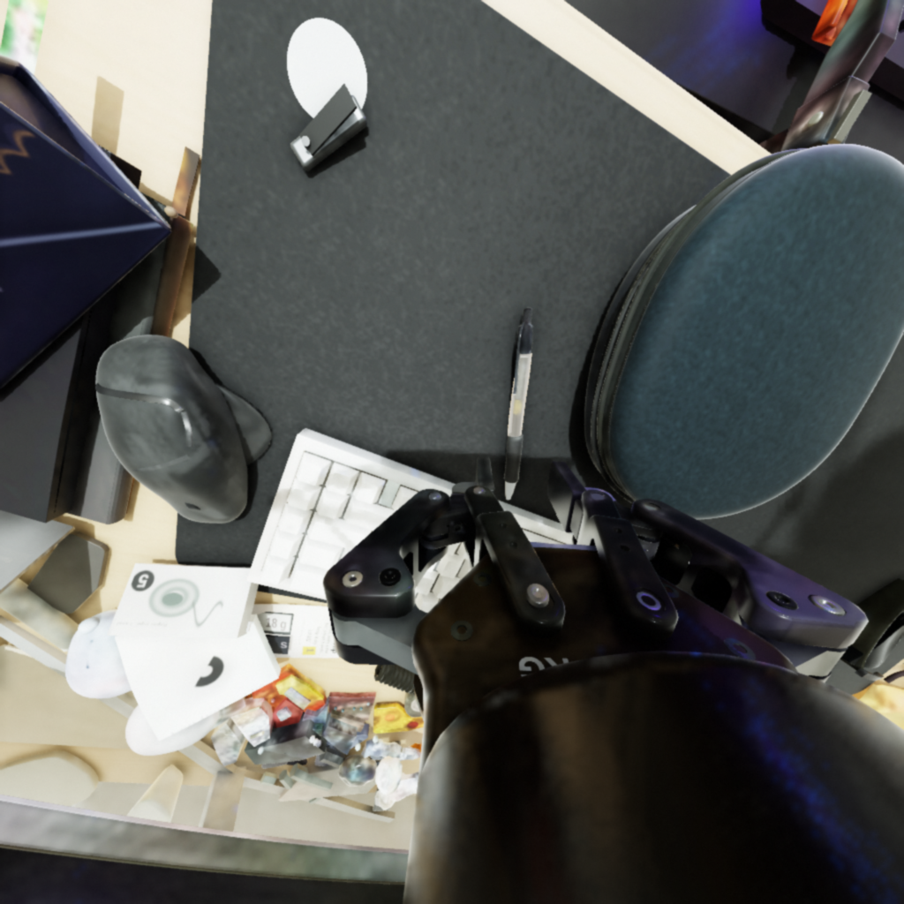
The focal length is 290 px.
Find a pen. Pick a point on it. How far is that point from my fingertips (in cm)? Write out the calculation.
Where the fingertips would meet: at (520, 475), depth ≈ 16.9 cm
Pen: at (509, 488), depth ≈ 23.3 cm
Forward = object depth - fingertip depth = 23.3 - 16.9 = 6.4 cm
Right of the fingertips ≈ 0.8 cm
Down from the fingertips ≈ 1.6 cm
Distance = √(forward² + right² + down²) = √(6.4² + 0.8² + 1.6²) = 6.6 cm
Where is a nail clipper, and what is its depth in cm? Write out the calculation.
Position in the image: (317, 141)
Opposite edges: (293, 152), (358, 102)
Size in pixels = √((358 - 293)² + (152 - 102)²) = 82 px
Real size ≈ 4.0 cm
Depth = focal length · real size / size in pixels = 290 · 4.0 / 82 = 14.1 cm
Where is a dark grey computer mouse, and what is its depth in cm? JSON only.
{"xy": [198, 475], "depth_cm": 16.8}
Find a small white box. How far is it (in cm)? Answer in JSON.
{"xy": [211, 612], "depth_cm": 22.1}
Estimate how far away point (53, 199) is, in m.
0.112
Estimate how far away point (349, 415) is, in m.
0.209
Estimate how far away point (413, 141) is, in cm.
15.8
